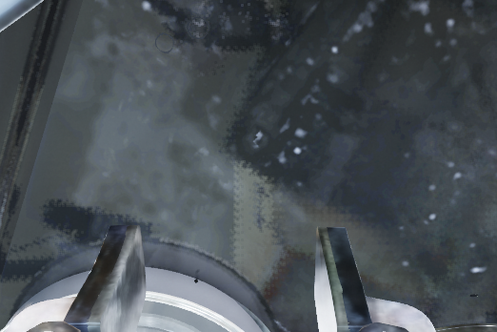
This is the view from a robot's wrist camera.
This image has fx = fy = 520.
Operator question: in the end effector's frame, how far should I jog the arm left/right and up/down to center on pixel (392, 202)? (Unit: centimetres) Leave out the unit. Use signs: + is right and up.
9.3, -7.3
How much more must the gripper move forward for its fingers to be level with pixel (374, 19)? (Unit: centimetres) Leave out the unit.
16.8
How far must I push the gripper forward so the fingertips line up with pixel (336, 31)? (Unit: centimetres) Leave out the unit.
16.8
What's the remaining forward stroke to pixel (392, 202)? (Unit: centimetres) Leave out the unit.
16.8
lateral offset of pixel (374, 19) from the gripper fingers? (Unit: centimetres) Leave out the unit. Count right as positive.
7.3
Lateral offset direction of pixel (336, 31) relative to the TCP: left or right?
right
